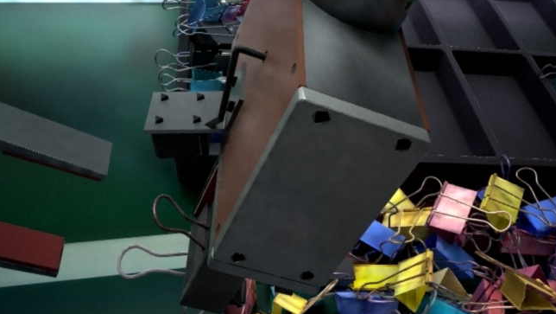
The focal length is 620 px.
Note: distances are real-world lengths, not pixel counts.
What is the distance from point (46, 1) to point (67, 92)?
0.213m

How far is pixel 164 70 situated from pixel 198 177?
0.230 metres

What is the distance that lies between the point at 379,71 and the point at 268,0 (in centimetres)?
8.6

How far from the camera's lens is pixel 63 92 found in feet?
2.459

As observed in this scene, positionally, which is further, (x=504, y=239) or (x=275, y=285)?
(x=504, y=239)

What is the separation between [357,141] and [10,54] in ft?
2.365

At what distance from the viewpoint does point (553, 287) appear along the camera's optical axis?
57.0 cm

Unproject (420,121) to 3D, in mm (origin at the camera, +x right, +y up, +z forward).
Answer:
(43, 11, 189)

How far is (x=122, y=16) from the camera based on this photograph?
0.890 metres

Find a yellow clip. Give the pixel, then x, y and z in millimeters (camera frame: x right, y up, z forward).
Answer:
[500,189], at (211, -31, 585)

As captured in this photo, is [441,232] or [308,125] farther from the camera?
[441,232]

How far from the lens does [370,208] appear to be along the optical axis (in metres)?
0.202

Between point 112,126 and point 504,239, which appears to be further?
point 112,126

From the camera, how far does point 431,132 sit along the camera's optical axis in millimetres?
724

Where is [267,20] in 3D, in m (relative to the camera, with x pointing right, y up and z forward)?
(-0.004, 0.056, 0.255)

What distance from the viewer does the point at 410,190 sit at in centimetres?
67.0

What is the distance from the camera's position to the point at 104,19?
87.8cm

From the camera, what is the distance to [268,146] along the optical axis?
189mm

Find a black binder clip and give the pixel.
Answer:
(202,226)
